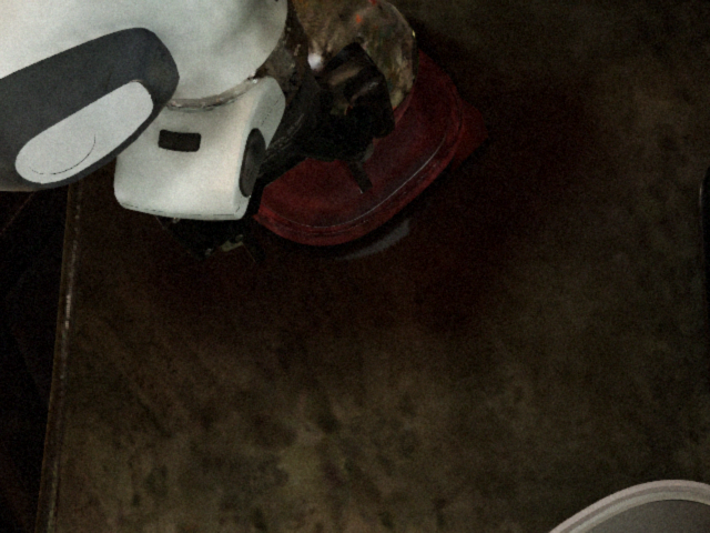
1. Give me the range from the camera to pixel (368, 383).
1.39 m or so.
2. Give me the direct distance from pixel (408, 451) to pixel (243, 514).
Approximately 0.10 m.
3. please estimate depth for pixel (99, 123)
Approximately 1.04 m.
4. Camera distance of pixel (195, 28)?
1.05 m, roughly.
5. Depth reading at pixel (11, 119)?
Roughly 1.02 m from the viewpoint.
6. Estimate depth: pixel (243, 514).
Somewhere near 1.36 m.
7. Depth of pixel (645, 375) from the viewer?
Close to 1.38 m.
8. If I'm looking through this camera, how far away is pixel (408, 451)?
That's 1.37 m.
